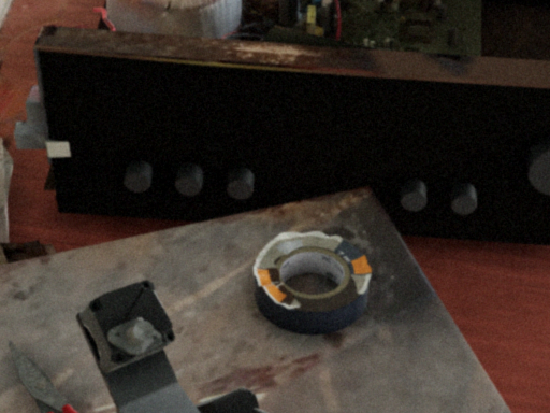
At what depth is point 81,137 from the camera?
34.61 inches

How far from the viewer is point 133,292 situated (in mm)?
474

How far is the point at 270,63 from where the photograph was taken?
0.826 metres

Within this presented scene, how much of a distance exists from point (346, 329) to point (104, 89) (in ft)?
0.887

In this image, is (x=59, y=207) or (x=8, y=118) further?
(x=8, y=118)

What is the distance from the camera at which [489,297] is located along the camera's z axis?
0.895 m

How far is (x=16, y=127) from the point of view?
0.895 metres

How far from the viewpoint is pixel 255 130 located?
0.864 metres

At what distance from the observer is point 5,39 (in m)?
1.133

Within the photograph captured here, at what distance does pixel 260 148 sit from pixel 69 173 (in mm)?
136

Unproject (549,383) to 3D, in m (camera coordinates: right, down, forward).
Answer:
(0.180, 0.116, 0.831)

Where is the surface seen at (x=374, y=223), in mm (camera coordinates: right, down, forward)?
(57, 10, 739)

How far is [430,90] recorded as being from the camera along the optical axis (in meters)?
0.831

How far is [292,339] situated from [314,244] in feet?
0.195

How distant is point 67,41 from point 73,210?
0.139 m

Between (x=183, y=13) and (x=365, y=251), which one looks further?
(x=183, y=13)

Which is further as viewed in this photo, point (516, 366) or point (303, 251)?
point (516, 366)

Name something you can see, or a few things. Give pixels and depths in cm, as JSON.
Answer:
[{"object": "red handled small scissors", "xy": [43, 399], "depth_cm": 61.7}]
